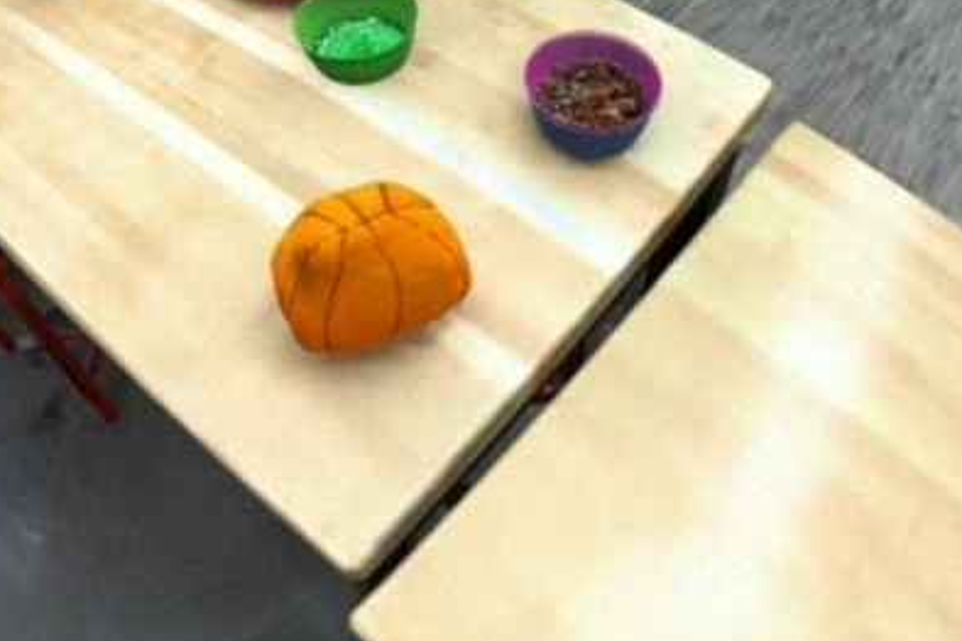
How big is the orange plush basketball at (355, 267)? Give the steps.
Actual size ≈ 13.8 cm
Opposite edges: (274, 297), (457, 231)
Size in the image = √((457 − 274)² + (297 − 231)²) = 195 px
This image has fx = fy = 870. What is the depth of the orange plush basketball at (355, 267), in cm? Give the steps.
Depth = focal length × actual size ÷ size in the image = 870 × 13.8 ÷ 195 = 61.6 cm
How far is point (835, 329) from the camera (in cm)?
62.2
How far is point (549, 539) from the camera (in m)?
0.585
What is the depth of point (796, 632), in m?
0.527
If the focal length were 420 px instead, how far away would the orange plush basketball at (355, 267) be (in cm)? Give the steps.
Depth = focal length × actual size ÷ size in the image = 420 × 13.8 ÷ 195 = 29.7 cm
